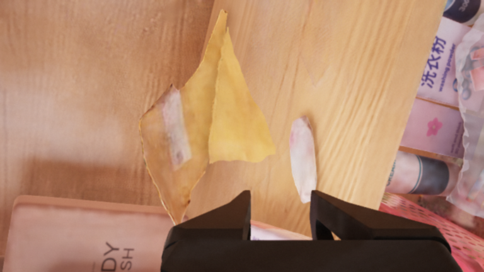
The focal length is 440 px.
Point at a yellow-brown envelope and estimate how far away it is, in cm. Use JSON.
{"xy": [212, 97], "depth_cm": 39.9}
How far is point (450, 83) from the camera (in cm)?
45.2
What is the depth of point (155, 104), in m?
0.328
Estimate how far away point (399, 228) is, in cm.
11.2
